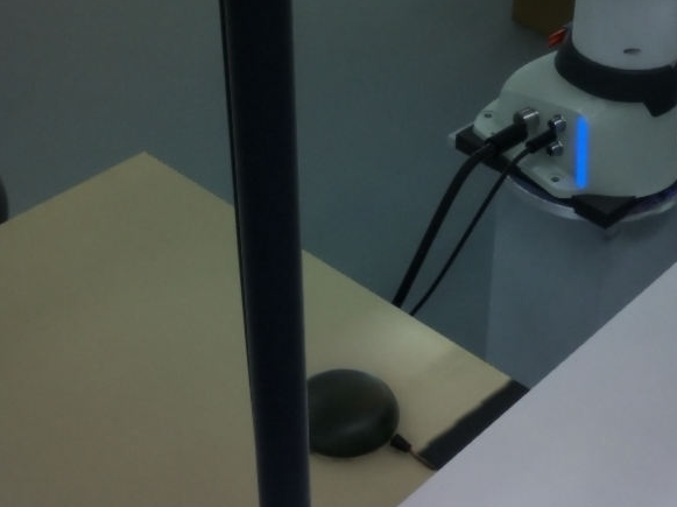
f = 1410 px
How far is pixel [470, 246] away from the black rounded dome at [368, 406]? Use a full sentence.
Answer:
The distance of pixel [470, 246] from the black rounded dome at [368, 406] is about 53.9 in.
Check whether the distance from the camera to the black rounded dome at [368, 406] exceeds 100 in.
Answer:
no
Checking: how far is pixel [451, 125] from pixel [415, 343]? Use a full sentence.
Answer:
From pixel [451, 125] to pixel [415, 343] it is 62.7 in.
Compute the depth of pixel [415, 343] in camera coordinates. Use a full sentence.
Answer:
From where the picture was taken, pixel [415, 343] is about 45.6 in away.
What distance separates pixel [642, 28] from the camera? Use a full sentence.
Answer:
From the lens, pixel [642, 28] is about 51.7 in away.
